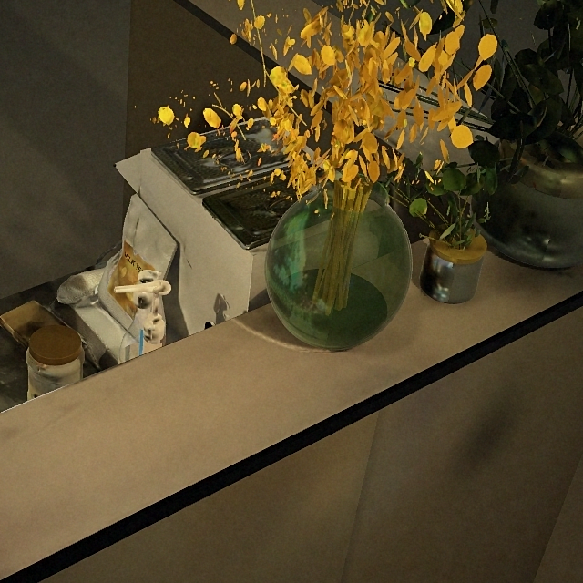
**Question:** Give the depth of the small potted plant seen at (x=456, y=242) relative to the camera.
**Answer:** ~2.08 m

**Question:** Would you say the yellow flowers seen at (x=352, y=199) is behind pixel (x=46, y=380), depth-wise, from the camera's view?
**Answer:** no

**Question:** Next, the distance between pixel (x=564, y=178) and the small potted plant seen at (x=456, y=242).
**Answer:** ~0.23 m

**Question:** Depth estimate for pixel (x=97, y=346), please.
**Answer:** ~2.35 m

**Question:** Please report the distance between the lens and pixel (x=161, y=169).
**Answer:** ~2.20 m

